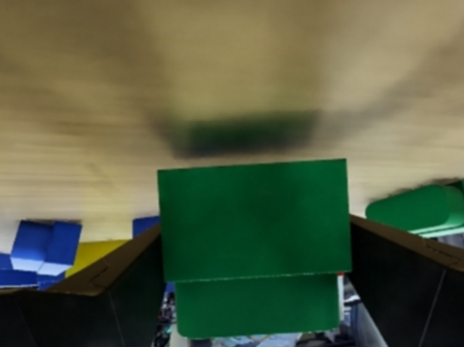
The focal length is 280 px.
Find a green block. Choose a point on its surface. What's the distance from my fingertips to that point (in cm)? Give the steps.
Where the fingertips would meet: pixel (246, 230), depth ~ 11.2 cm
Green block: pixel (245, 263), depth ~ 9.3 cm
Ahead = object depth - fingertip depth = 9.3 - 11.2 = -1.9 cm
Right of the fingertips ~ -0.2 cm
Down from the fingertips ~ 1.0 cm
Distance = sqrt(ahead**2 + right**2 + down**2) = sqrt((-1.9)**2 + (-0.2)**2 + 1.0**2) = 2.2 cm
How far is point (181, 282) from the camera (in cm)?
9.6
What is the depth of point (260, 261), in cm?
9.3
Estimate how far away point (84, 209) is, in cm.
18.8
